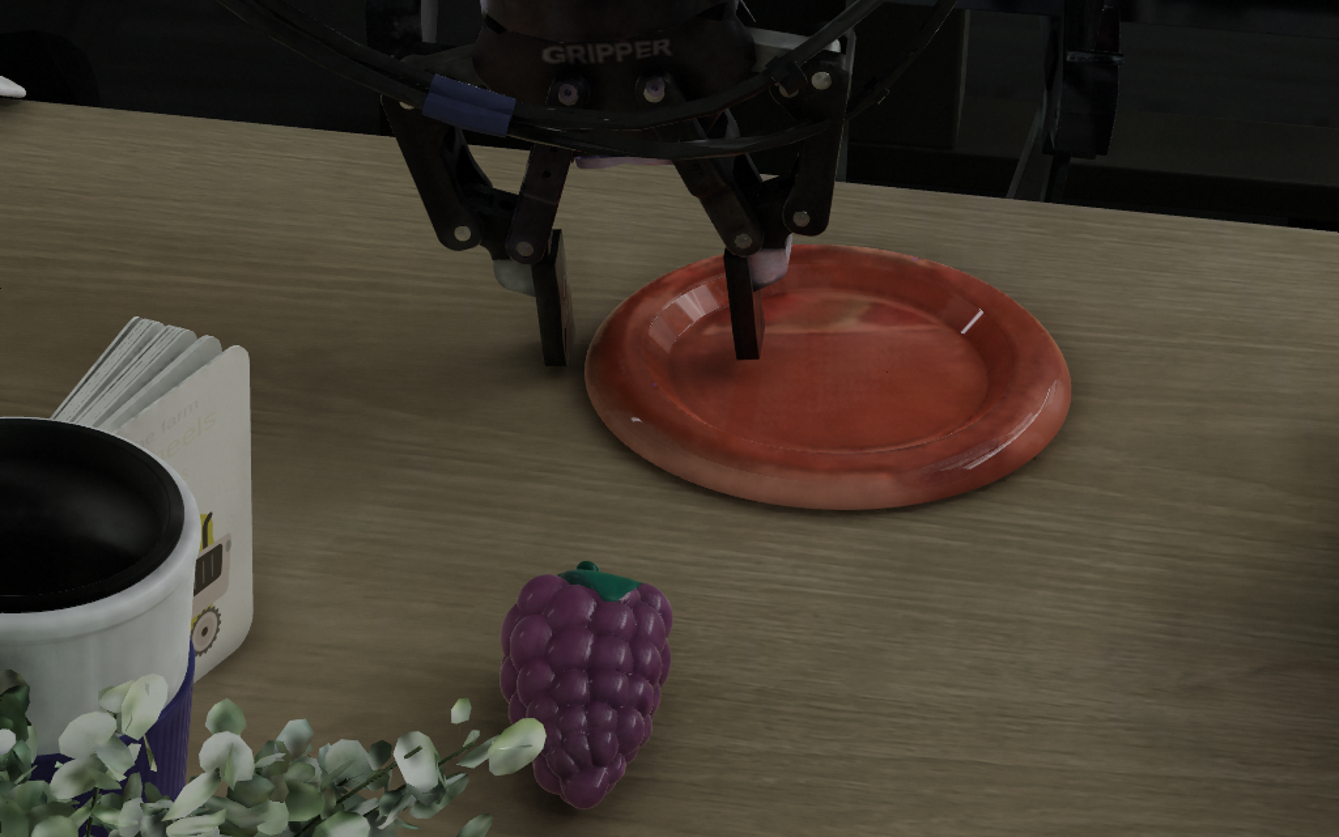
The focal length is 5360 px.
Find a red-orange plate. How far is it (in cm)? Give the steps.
Pixel: (853, 421)
Opposite edges: (584, 377), (1069, 377)
Apparent size = 1069 - 584 = 485 px
Real size ≈ 14.7 cm
Distance = focal length * real size / apparent size = 5360 * 14.7 / 485 = 162.5 cm
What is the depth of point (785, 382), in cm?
162.4
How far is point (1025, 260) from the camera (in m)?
1.694
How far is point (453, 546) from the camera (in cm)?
155.2
